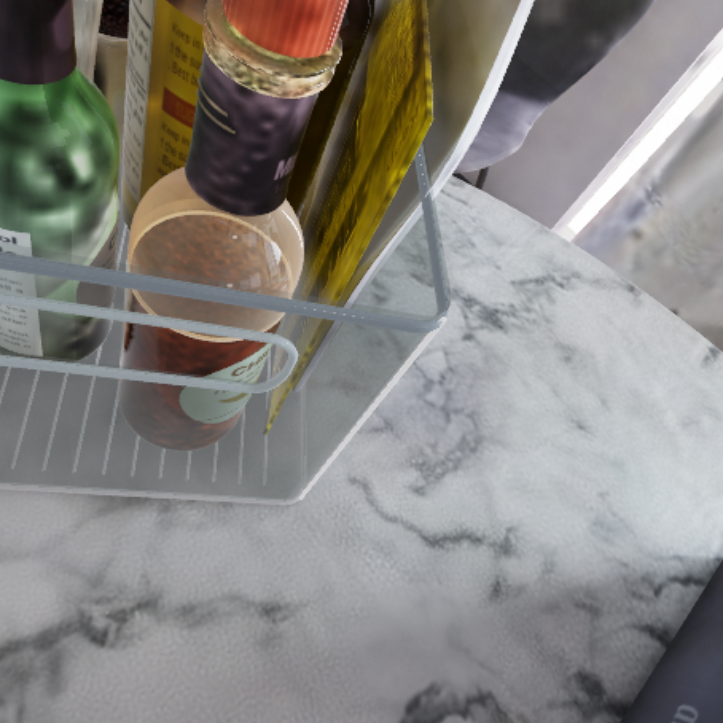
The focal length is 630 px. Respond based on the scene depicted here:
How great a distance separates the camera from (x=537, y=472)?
297 millimetres

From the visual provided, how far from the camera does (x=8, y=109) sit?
0.502ft

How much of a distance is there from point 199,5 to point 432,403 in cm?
18.7

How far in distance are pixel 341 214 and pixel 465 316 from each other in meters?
0.156

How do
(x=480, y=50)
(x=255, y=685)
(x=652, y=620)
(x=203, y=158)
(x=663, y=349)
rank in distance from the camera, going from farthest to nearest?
(x=663, y=349), (x=652, y=620), (x=255, y=685), (x=480, y=50), (x=203, y=158)

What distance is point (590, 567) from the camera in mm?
279

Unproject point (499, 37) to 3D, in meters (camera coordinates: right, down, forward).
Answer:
(0.035, -0.083, 0.161)

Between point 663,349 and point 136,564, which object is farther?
point 663,349

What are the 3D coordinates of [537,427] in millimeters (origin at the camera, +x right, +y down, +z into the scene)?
(87, 33, 311)

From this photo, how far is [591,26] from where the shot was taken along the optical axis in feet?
3.334

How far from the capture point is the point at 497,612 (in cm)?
25.3

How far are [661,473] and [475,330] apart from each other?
0.395 ft

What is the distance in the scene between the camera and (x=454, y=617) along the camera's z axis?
9.67 inches

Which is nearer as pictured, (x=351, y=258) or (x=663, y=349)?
(x=351, y=258)

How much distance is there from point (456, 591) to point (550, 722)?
0.057 metres

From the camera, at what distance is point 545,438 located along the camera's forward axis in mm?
309

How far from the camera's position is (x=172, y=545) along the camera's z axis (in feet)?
0.733
